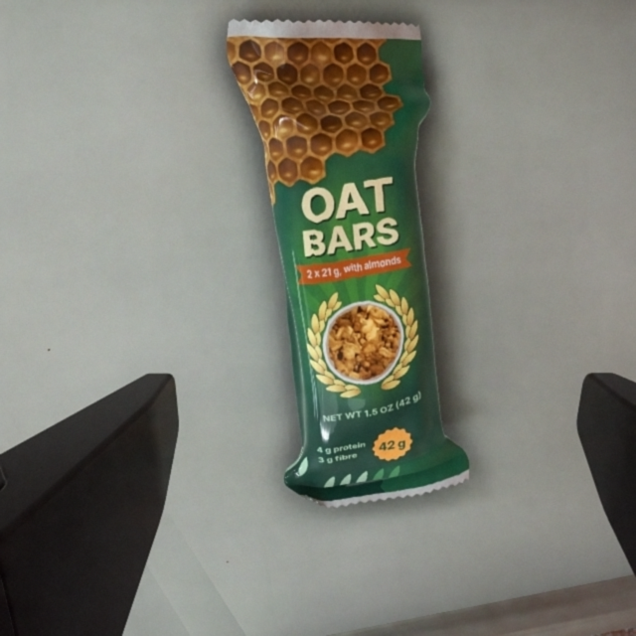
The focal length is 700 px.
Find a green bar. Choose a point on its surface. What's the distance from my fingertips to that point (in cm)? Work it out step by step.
Where the fingertips would meet: pixel (377, 404), depth ≈ 11.2 cm
Green bar: pixel (359, 117), depth ≈ 18.6 cm
Ahead = object depth − fingertip depth = 18.6 − 11.2 = 7.4 cm
Right of the fingertips ≈ 0.1 cm
Down from the fingertips ≈ -6.7 cm
Total distance = √(ahead² + right² + down²) = √(7.4² + 0.1² + (-6.7)²) = 10.0 cm
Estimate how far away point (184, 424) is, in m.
0.217
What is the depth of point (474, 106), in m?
0.210
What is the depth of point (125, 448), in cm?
8.7
